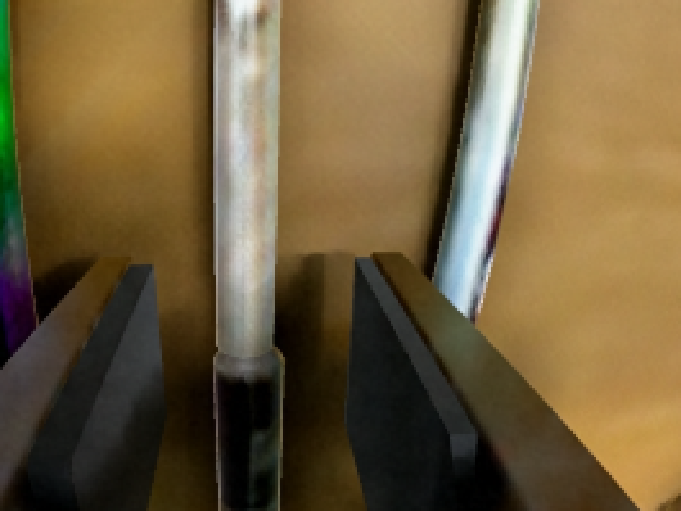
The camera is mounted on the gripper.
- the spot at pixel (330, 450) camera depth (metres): 0.103
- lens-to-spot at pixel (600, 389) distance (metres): 0.108
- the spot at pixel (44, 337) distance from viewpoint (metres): 0.048
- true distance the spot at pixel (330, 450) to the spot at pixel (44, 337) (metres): 0.067
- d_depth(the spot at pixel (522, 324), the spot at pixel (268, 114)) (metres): 0.026
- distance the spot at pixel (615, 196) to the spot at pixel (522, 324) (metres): 0.028
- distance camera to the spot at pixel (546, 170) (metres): 0.092
